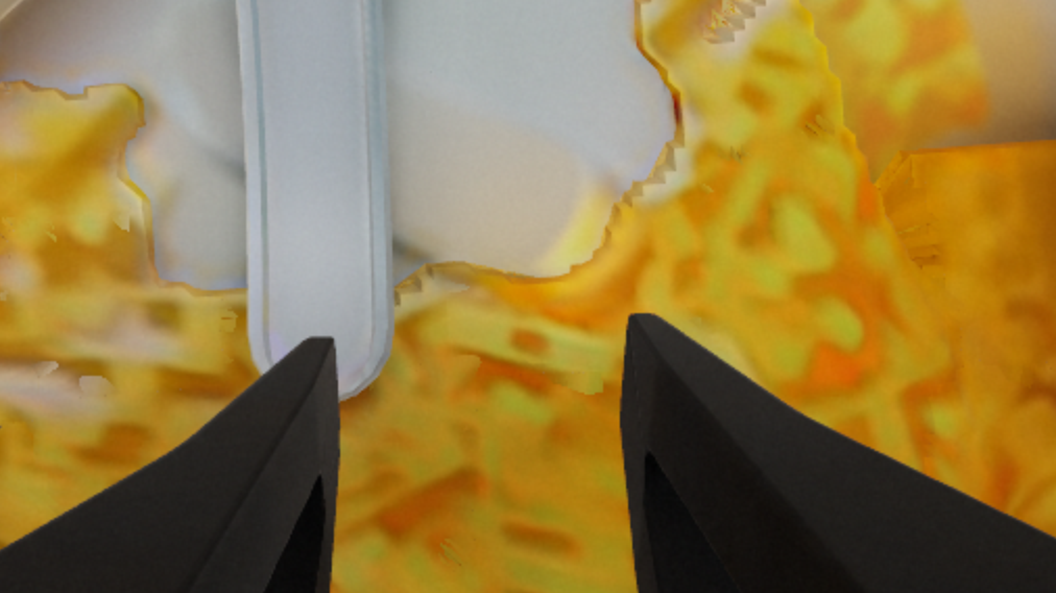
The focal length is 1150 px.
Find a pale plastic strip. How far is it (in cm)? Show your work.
Position in the image: (337, 165)
Edge pixels: (244, 137), (387, 131)
Size in the image = sqrt((387 - 244)**2 + (137 - 131)**2) = 143 px
True size ~ 2.0 cm
Distance = focal length * true size / size in the image = 1150 * 2.0 / 143 = 16.1 cm
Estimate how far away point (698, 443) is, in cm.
8.6
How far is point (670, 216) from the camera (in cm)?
16.3
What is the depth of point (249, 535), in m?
0.08
